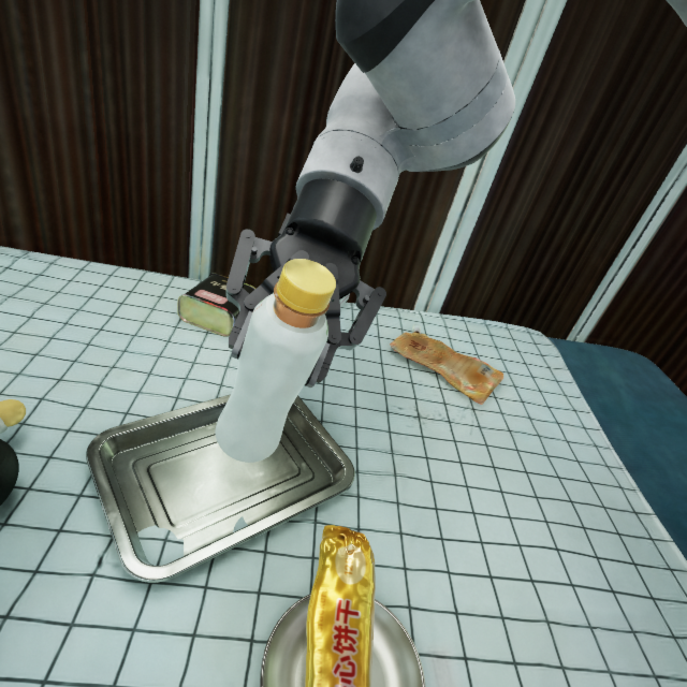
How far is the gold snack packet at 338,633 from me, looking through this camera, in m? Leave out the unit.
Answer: 0.327
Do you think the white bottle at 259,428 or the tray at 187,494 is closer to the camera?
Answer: white bottle
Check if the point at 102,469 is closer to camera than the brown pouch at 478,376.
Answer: yes
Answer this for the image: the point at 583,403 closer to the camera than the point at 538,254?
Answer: yes
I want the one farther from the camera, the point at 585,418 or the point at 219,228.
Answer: point at 219,228
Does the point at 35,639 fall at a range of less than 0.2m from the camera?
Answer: no
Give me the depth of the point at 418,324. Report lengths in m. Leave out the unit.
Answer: 0.808
